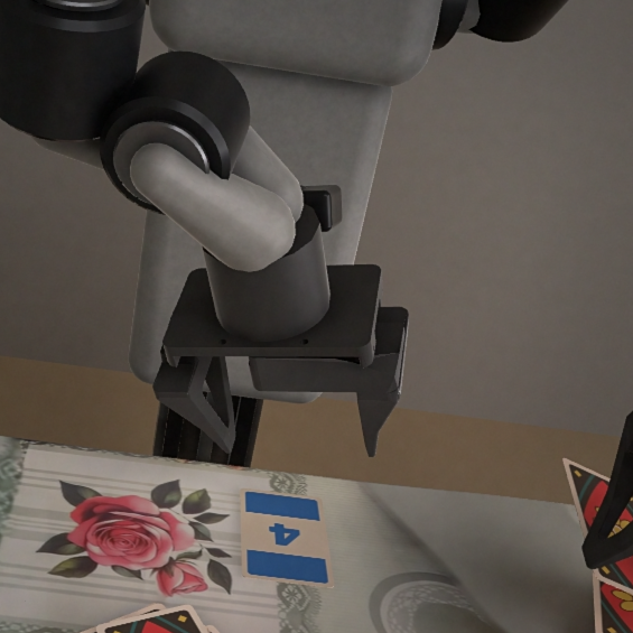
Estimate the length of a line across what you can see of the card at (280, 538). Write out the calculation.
Physical span ≈ 5.4 cm
Endpoints: (241, 538), (326, 538)
Span in the image = 326 − 241 = 85 px
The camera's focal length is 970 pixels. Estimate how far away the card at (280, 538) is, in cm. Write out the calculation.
Depth = focal length × physical span ÷ span in the image = 970 × 5.4 ÷ 85 = 61.6 cm
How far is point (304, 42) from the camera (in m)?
0.66
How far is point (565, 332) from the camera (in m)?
2.33
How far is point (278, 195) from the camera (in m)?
0.44
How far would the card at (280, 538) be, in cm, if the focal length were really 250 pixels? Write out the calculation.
Depth = focal length × physical span ÷ span in the image = 250 × 5.4 ÷ 85 = 15.9 cm
